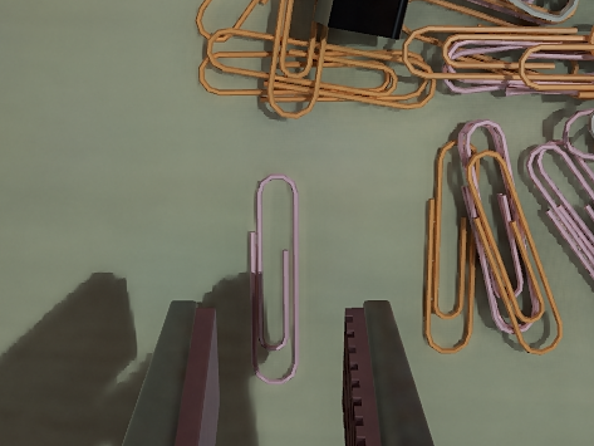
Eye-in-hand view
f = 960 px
How far into the scene is the pink paper clip seen at (256, 238), counting from the camera (millimetres)?

~204 millimetres

Work out how far the orange paper clip seen at (457, 310) is from the camera's viewpoint. Report lengths in millimetres.

~207 millimetres

Between the spot at pixel (230, 391) and the orange paper clip seen at (457, 310), what's the distance (millimetres)?

~53 millimetres

